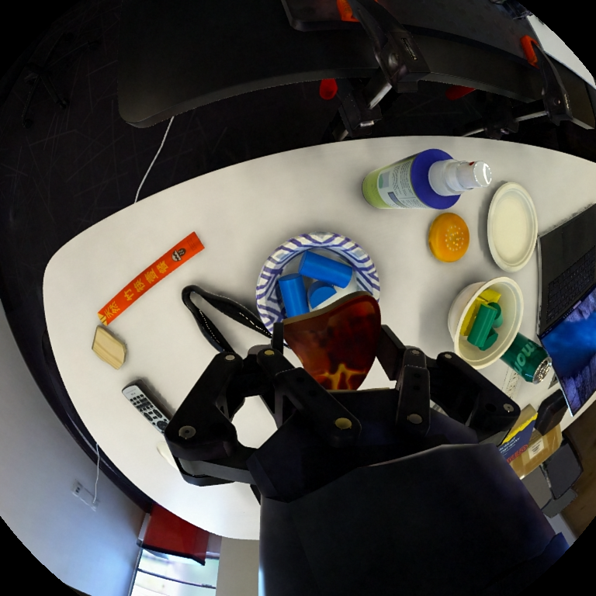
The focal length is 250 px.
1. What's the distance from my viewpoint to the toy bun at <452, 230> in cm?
29.4 cm.
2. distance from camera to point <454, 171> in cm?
13.2 cm.
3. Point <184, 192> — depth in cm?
28.0 cm.
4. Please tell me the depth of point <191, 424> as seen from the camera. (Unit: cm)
7.0 cm.
